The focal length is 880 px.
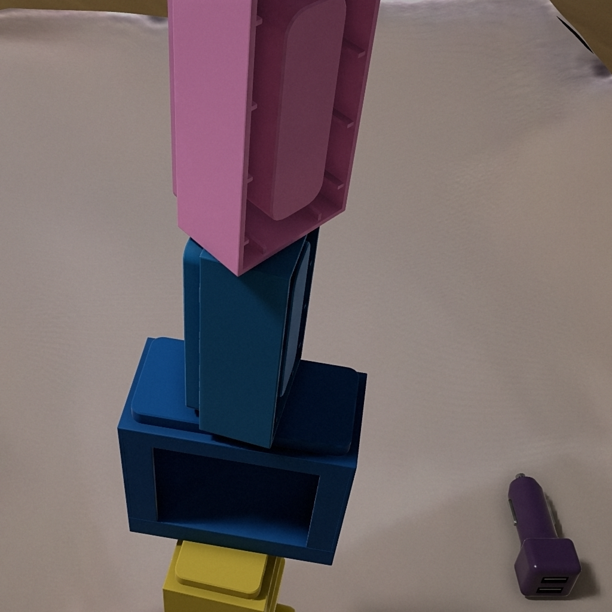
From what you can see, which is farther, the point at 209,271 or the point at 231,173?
the point at 209,271

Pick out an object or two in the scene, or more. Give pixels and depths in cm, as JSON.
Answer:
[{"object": "pink toy brick", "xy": [231, 155], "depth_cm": 15.7}, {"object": "hollow blue toy", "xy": [173, 464], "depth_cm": 28.1}, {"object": "blue toy brick", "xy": [262, 327], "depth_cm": 19.2}, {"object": "purple car charger", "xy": [532, 511], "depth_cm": 45.8}]

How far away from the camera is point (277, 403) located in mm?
234

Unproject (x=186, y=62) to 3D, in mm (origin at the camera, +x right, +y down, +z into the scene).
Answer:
(-21, -42, 153)

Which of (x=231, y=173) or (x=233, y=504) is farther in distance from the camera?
(x=233, y=504)

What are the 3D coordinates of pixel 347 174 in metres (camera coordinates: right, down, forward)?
(0.009, -0.028, 0.185)

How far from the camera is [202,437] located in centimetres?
23.2

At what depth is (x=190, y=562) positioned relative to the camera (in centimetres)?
26.9

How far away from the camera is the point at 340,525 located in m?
0.253

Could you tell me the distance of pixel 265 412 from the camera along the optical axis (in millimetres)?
215

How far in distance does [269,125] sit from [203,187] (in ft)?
0.065

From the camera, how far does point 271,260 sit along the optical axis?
18.2 centimetres

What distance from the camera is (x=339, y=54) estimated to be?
15.8 cm

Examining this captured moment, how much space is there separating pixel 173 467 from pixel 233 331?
0.325 ft

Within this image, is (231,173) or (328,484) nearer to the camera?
(231,173)

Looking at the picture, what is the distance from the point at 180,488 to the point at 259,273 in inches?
4.65

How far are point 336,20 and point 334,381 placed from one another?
0.115m

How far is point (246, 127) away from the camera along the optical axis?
0.150 m
